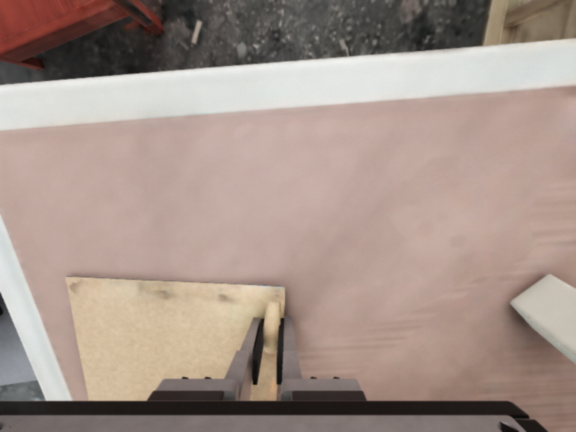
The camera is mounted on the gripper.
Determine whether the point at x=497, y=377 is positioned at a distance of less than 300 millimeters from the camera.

Yes.

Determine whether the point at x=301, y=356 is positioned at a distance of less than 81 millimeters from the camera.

No.

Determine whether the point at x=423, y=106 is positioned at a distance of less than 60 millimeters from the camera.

No.

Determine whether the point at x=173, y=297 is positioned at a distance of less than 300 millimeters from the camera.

Yes.

